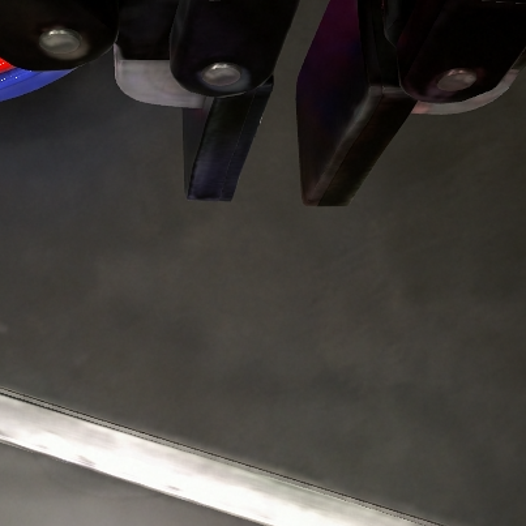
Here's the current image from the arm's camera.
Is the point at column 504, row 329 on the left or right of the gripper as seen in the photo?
The answer is right.
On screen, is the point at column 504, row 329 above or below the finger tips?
In the picture, the point at column 504, row 329 is below the finger tips.
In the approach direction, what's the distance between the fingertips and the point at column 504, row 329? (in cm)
11.7 cm along the approach axis.
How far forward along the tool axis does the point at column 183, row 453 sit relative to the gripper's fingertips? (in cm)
18.3 cm more.
